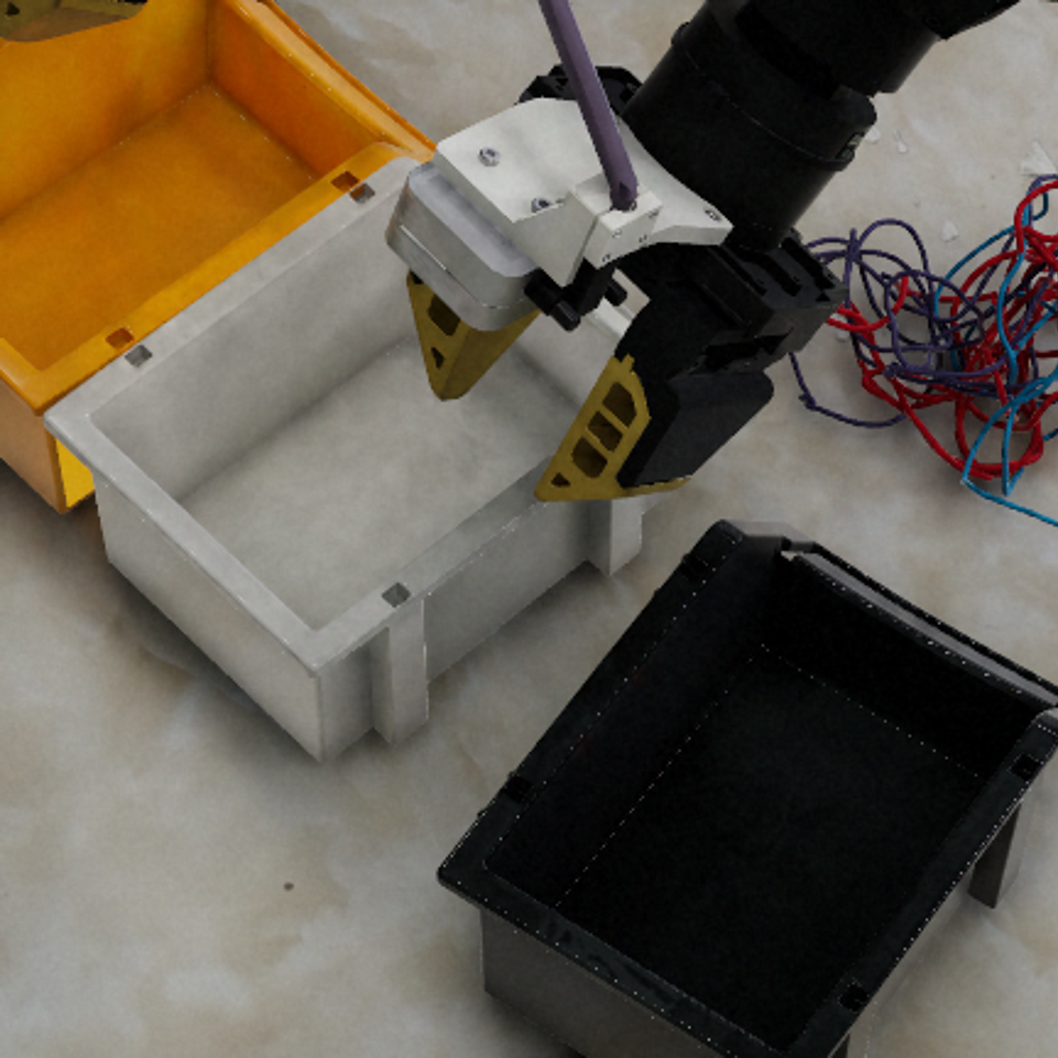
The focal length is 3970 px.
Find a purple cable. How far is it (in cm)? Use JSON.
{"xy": [924, 348], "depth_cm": 125.8}
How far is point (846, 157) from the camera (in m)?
1.081
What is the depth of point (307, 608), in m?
1.219
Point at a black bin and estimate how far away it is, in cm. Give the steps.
Pixel: (765, 895)
Edge pixels: (575, 694), (928, 946)
Span in the image = sqrt((928 - 575)^2 + (946 - 694)^2) = 434 px
Real span ≈ 12.4 cm
Distance = focal length * real span / span in the image = 3970 * 12.4 / 434 = 113.4 cm
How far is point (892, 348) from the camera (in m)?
1.253
